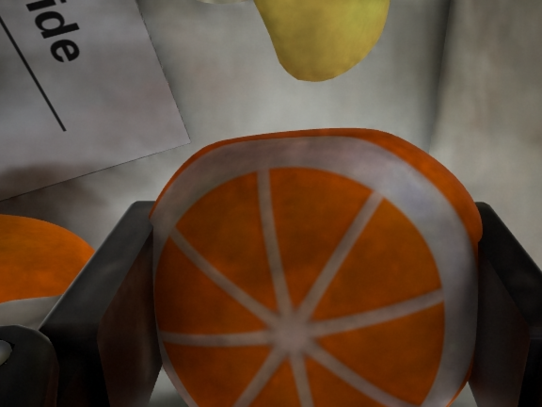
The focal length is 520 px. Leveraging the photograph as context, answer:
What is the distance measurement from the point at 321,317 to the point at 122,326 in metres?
0.025

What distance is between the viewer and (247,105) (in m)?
0.167

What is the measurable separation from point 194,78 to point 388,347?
111 millimetres

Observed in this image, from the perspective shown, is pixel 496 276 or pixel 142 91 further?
pixel 142 91

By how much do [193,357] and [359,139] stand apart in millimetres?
40

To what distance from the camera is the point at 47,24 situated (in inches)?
5.35

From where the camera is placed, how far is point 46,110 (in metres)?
0.150

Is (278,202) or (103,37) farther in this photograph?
(103,37)

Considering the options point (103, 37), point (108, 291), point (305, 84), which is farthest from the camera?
point (305, 84)

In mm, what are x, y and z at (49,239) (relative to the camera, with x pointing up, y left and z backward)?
(-9, 56, -137)

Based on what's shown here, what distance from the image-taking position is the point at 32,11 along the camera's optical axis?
0.133m

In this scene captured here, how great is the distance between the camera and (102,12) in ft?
0.450

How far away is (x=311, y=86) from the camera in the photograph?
16.8 centimetres

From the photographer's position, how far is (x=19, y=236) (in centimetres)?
13.4

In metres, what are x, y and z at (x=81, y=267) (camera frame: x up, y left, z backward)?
(-0.016, 0.048, -0.137)

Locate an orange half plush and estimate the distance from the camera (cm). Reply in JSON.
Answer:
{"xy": [237, 303], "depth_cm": 7.1}

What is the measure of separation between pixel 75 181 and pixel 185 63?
0.052 meters

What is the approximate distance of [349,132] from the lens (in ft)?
0.250
